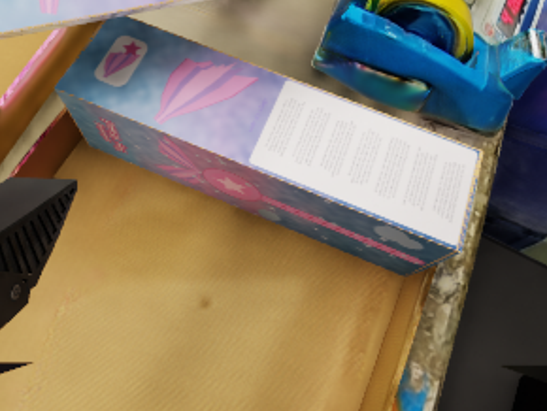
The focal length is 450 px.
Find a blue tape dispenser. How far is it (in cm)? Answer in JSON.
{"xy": [368, 48], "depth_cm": 42.3}
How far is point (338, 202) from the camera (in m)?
0.321
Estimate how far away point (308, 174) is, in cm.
32.8
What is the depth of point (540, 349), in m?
0.796
